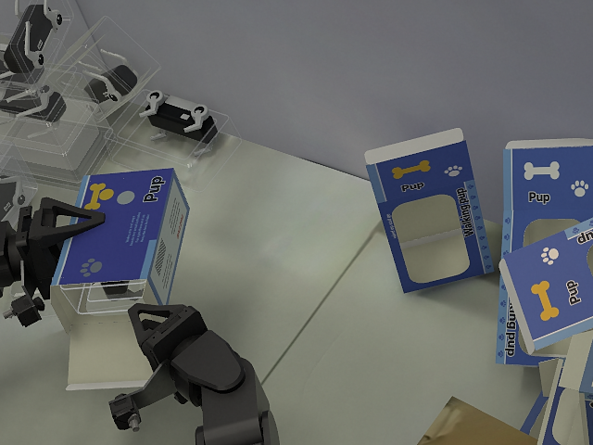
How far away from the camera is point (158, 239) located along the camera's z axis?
1709mm

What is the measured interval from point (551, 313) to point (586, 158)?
0.208 meters

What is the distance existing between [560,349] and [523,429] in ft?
0.483

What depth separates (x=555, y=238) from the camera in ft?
5.184

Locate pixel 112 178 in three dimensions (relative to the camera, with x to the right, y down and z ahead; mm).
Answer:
(-220, -53, 1791)

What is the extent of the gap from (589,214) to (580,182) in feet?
0.124

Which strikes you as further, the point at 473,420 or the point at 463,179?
the point at 463,179

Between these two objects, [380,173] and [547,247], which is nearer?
[547,247]

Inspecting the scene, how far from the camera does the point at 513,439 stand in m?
1.535

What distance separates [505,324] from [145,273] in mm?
409

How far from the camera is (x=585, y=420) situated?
1.362 meters

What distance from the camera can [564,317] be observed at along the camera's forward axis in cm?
154.1

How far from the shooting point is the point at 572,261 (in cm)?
156.2

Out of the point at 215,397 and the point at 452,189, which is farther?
the point at 452,189

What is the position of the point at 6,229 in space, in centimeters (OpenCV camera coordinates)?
(-34.3, 0.8, 176.7)

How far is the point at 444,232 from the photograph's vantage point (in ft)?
6.222

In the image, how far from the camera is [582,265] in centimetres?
155.5
